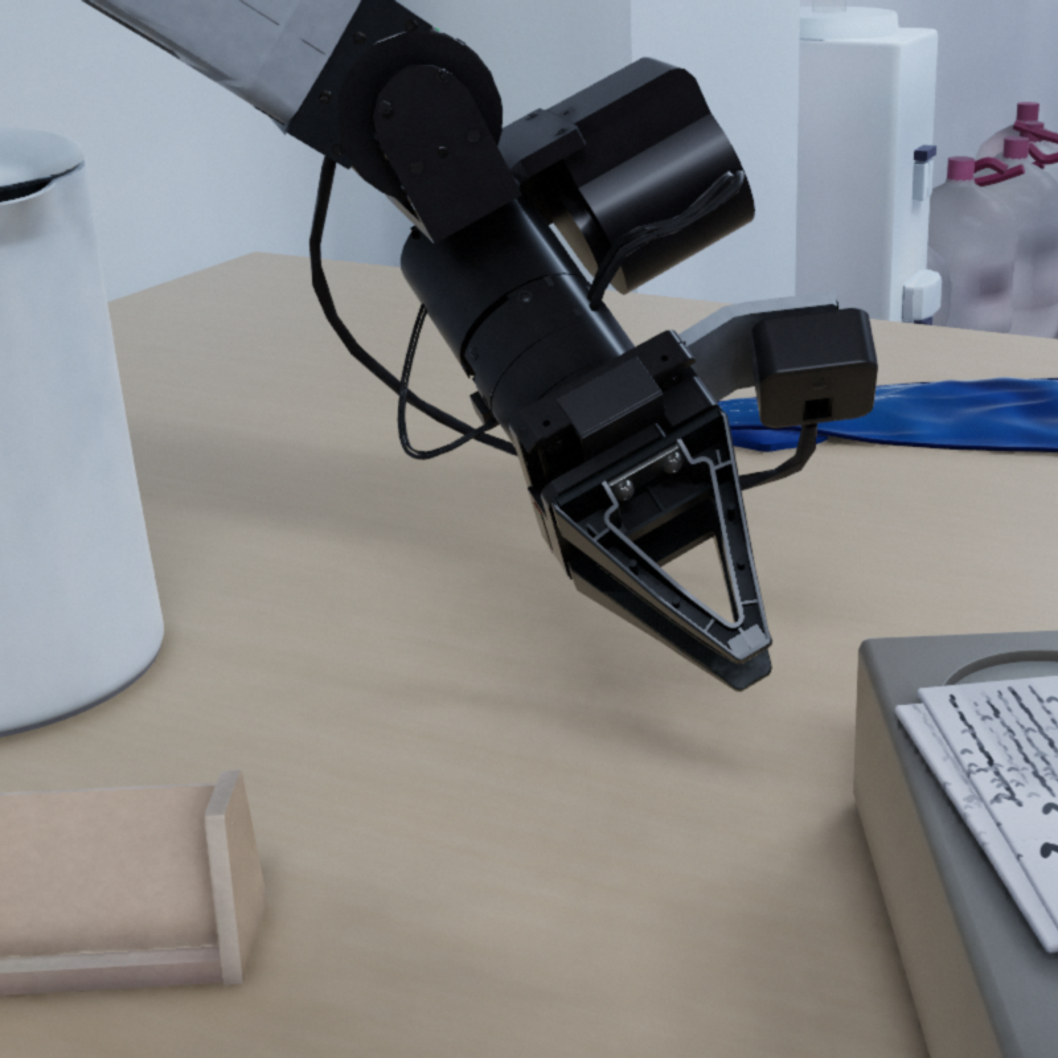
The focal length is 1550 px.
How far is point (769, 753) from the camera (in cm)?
63.0
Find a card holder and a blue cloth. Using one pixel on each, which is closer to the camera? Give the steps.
Card holder: at (154, 847), depth ≈ 50.7 cm
Blue cloth: at (1026, 423), depth ≈ 97.3 cm
Comparison: 50.7 < 97.3
Closer to the camera: card holder
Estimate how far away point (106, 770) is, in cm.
62.0
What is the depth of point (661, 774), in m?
0.616
